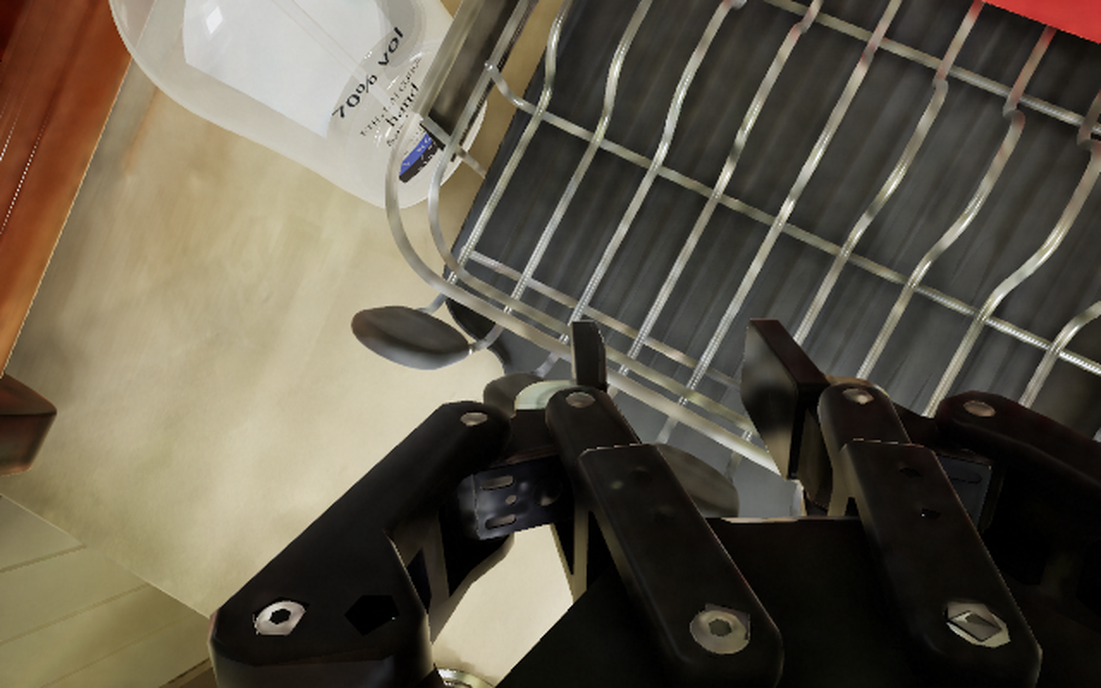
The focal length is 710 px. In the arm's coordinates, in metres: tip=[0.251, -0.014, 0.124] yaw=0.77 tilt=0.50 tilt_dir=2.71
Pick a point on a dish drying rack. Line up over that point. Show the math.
Dish drying rack: at (439, 344)
Where the gripper would land: (678, 362)
Gap right in the image ≈ -0.088 m
Gap up in the image ≈ 0.006 m
Image right, in the arm's axes = (cos(yaw), sin(yaw)) = (cos(0.77), sin(0.77)) = (0.718, 0.696)
Image up, in the arm's axes = (-sin(yaw), cos(yaw)) = (-0.696, 0.718)
Move = gap right * image right + gap up * image up = -0.088 * (0.718, 0.696) + 0.006 * (-0.696, 0.718) = (-0.067, -0.057) m
Goal = tip + move = (0.251, -0.014) + (-0.067, -0.057) = (0.184, -0.071) m
Distance to move = sqrt((-0.067)^2 + (-0.057)^2) = 0.088 m
Lined up before moving (within 0.02 m)? 0.088 >= 0.02, so no
